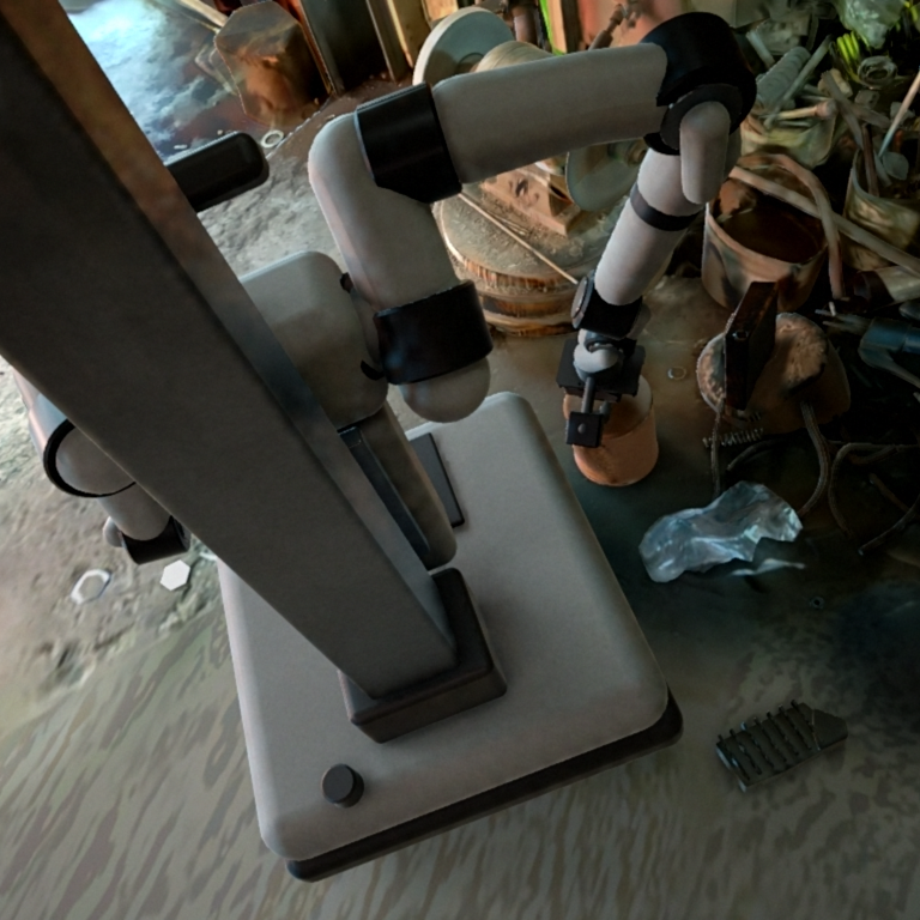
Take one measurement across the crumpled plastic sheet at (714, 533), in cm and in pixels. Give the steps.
Physical size ≈ 19.8 cm
Edges: (644, 564), (786, 503)
Size in pixels = √((786 - 644)² + (564 - 503)²) = 155 px
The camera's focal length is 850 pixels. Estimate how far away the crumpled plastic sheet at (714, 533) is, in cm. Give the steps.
Distance = focal length × physical size / size in pixels = 850 × 19.8 / 155 = 108.6 cm
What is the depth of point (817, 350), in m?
1.14
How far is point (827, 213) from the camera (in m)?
1.21
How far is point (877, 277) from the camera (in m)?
1.21
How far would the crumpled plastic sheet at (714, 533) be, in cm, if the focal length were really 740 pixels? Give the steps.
Distance = focal length × physical size / size in pixels = 740 × 19.8 / 155 = 94.5 cm
